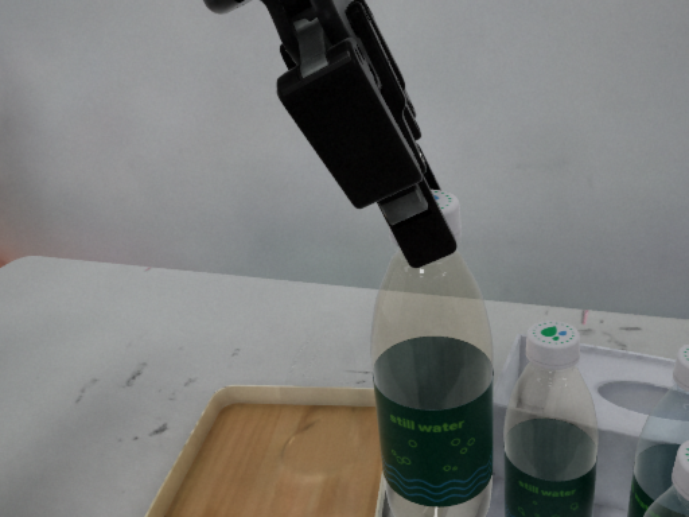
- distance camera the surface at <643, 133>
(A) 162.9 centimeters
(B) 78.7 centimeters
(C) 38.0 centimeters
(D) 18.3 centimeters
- B
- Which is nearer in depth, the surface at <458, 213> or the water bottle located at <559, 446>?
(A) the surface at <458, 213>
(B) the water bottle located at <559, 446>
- A
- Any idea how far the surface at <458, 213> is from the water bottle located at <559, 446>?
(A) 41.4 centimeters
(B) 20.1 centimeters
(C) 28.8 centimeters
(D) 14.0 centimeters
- B
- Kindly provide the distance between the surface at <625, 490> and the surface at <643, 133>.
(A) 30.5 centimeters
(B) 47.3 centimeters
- B
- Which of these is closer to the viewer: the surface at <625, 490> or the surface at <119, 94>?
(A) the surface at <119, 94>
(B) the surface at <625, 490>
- B
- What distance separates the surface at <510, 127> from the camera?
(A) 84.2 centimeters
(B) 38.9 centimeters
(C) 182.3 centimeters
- A
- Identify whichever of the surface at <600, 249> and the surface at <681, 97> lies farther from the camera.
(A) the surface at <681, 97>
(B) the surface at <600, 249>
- B
